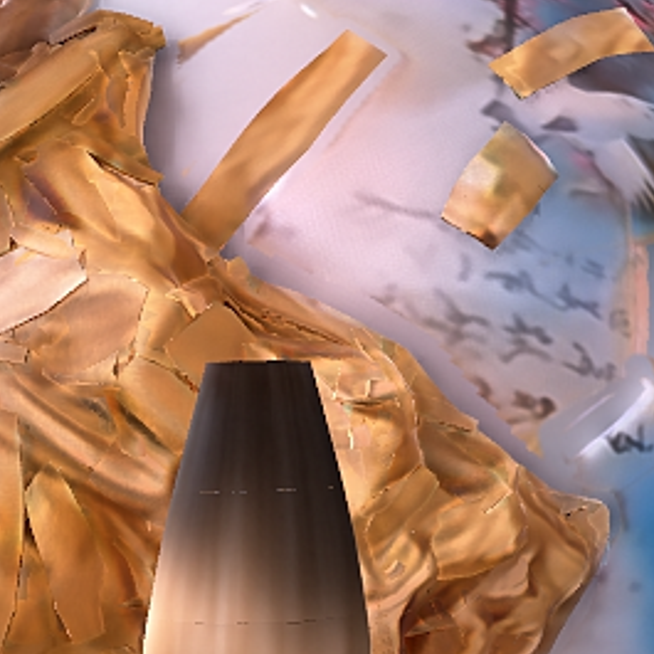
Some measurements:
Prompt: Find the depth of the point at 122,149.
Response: 17.1 centimeters

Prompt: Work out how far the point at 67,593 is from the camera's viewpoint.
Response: 10.0 centimeters

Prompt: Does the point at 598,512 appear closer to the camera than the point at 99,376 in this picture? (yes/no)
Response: no

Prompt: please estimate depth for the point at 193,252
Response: 16.5 centimeters

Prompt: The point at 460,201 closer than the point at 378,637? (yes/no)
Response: no

